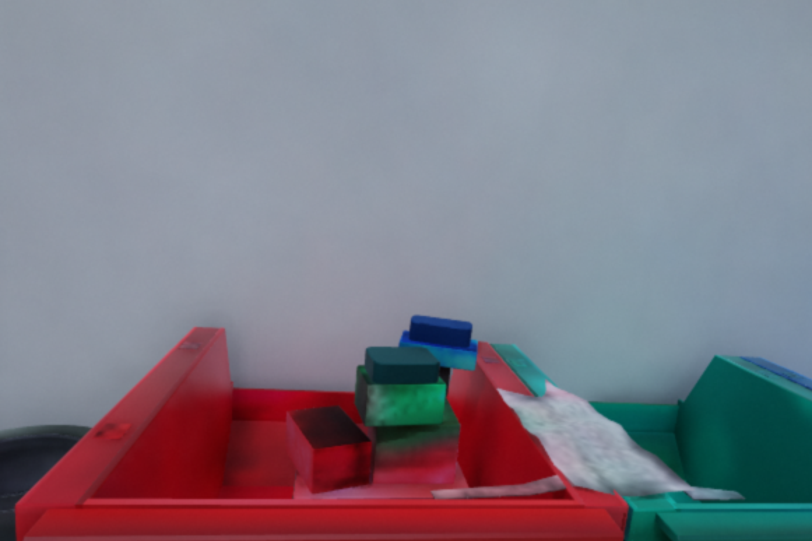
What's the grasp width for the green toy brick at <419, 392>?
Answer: Probably around 31 mm.
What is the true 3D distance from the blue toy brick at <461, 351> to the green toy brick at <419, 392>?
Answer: Roughly 27 mm in a straight line.
